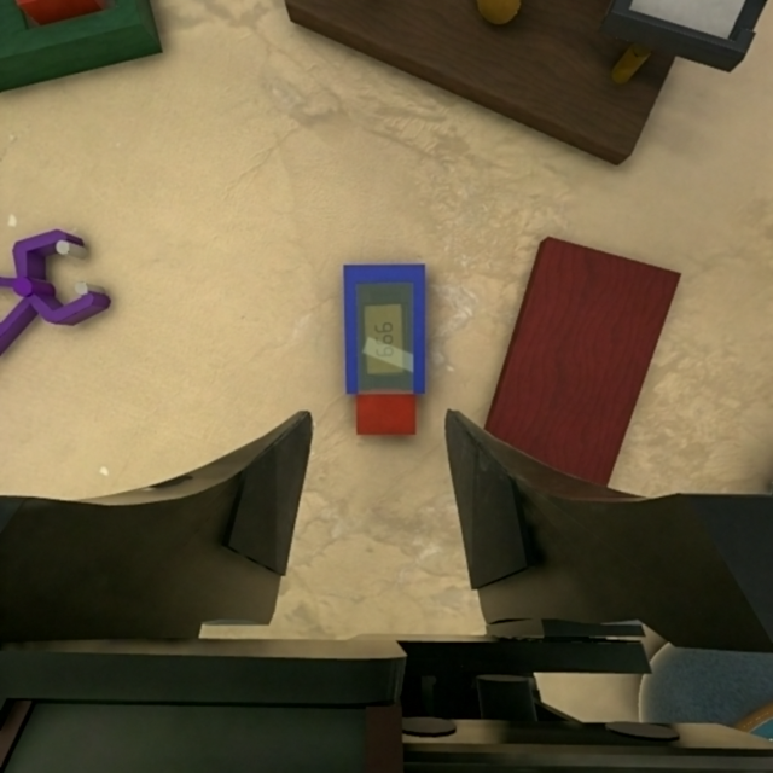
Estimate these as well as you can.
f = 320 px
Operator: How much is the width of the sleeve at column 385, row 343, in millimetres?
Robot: 46 mm
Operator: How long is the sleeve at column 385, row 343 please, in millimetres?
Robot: 72 mm
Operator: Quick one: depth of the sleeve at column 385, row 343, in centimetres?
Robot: 18.1 cm
